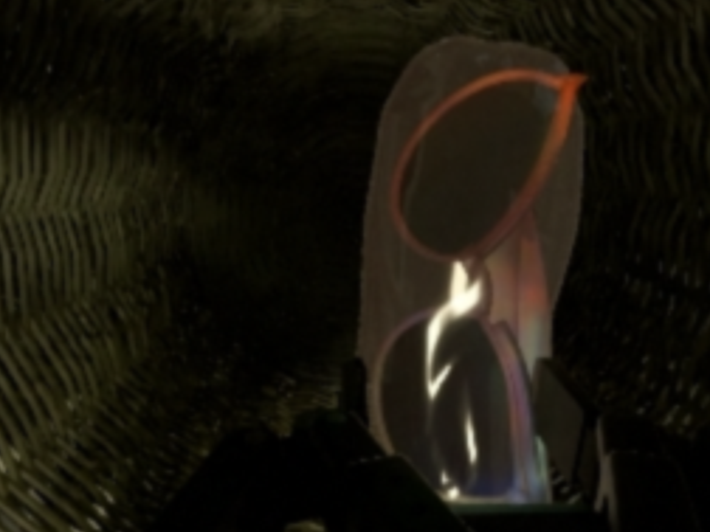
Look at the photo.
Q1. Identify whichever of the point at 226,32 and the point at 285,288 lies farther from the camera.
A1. point at 285,288

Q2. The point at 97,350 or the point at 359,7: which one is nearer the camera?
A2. point at 97,350

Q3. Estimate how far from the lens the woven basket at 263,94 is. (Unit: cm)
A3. 26.4

